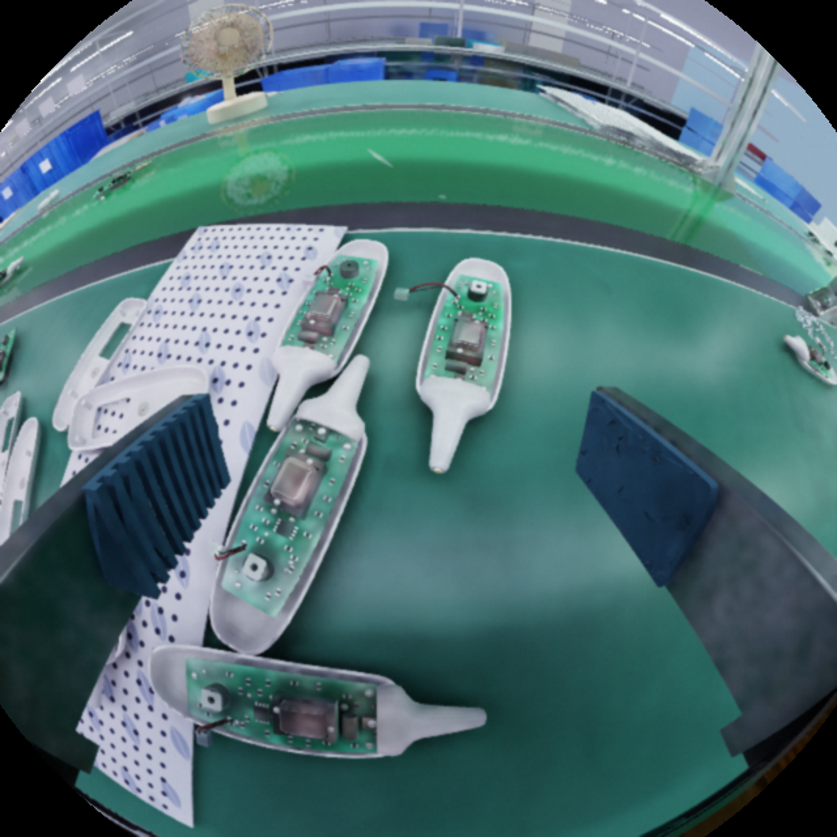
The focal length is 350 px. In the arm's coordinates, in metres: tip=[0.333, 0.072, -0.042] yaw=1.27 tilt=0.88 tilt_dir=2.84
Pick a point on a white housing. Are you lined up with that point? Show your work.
White housing: pixel (481, 314)
Where the gripper would land if lowered vertically: (400, 494)
Gap right in the image ≈ 0.038 m
Gap up in the image ≈ 0.078 m
Image right, in the arm's axes = (cos(yaw), sin(yaw)) = (cos(1.27), sin(1.27)) = (0.296, 0.955)
Image up, in the arm's axes = (-sin(yaw), cos(yaw)) = (-0.955, 0.296)
Move = gap right × image right + gap up × image up = 0.038 × (0.296, 0.955) + 0.078 × (-0.955, 0.296) = (-0.063, 0.059) m
Goal = tip + move = (0.333, 0.072) + (-0.063, 0.059) = (0.270, 0.131) m
Length of the move = √((-0.063)² + 0.059²) = 0.086 m
Lined up (within 0.02 m)? 0.086 ≥ 0.02, so no
